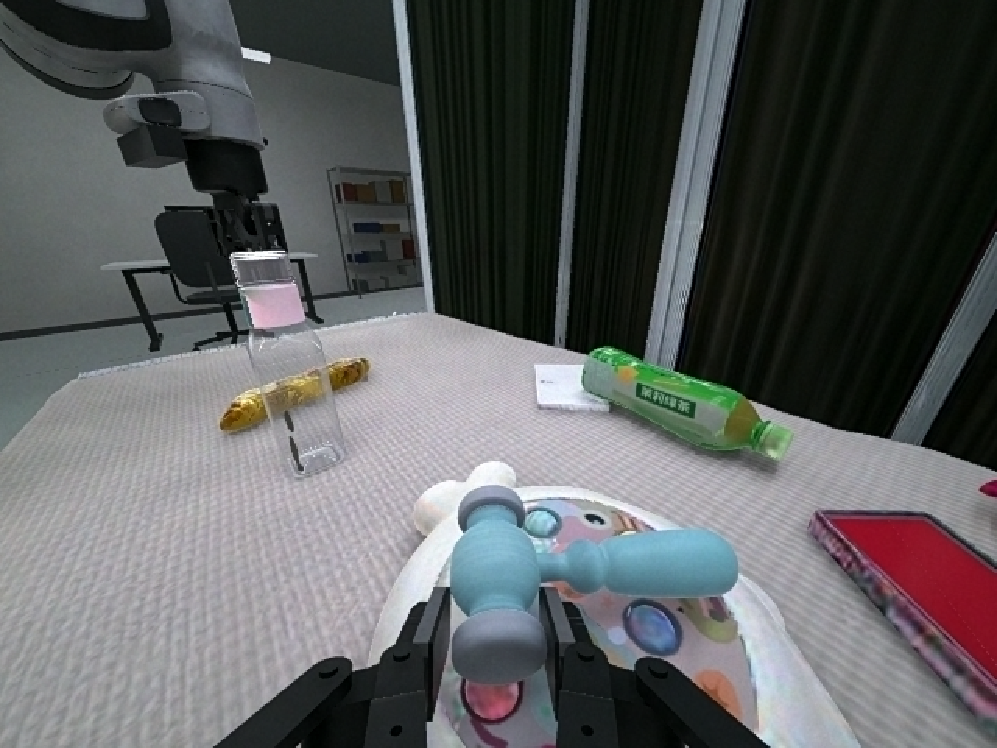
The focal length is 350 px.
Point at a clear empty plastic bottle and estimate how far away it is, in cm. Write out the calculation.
Position in the image: (285, 349)
Opposite edges: (265, 286), (322, 468)
Apparent size = √((322 − 265)² + (468 − 286)²) = 191 px
Actual size ≈ 17.9 cm
Distance = focal length × actual size / apparent size = 350 × 17.9 / 191 = 32.8 cm
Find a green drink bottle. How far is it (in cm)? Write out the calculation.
Position in the image: (606, 373)
Opposite edges: (664, 428), (683, 374)
Apparent size = √((683 − 664)² + (428 − 374)²) = 57 px
Actual size ≈ 6.3 cm
Distance = focal length × actual size / apparent size = 350 × 6.3 / 57 = 38.7 cm
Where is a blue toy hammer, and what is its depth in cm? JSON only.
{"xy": [480, 557], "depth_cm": 13.5}
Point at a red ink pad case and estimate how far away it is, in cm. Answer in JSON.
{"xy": [930, 555], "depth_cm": 22.3}
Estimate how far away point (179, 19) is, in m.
0.329
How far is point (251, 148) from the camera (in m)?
0.399
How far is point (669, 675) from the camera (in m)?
0.092
